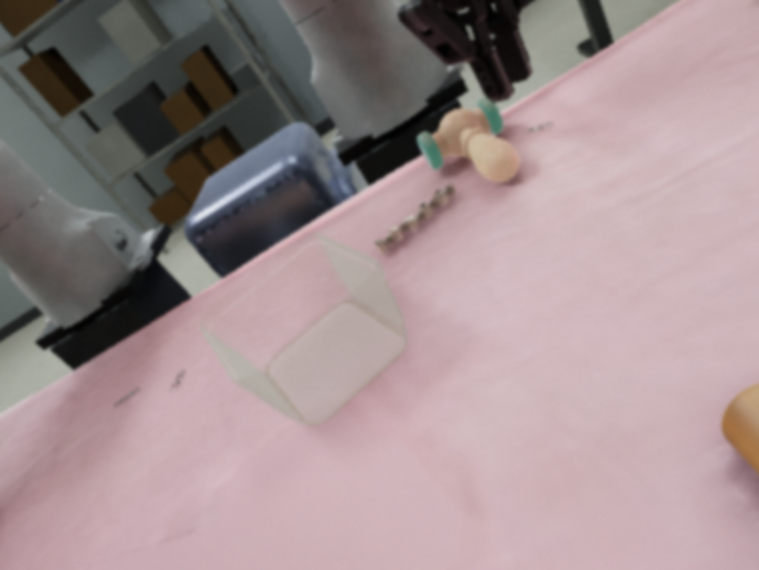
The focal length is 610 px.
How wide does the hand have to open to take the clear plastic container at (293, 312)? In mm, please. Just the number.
102
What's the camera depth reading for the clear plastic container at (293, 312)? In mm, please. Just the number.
468
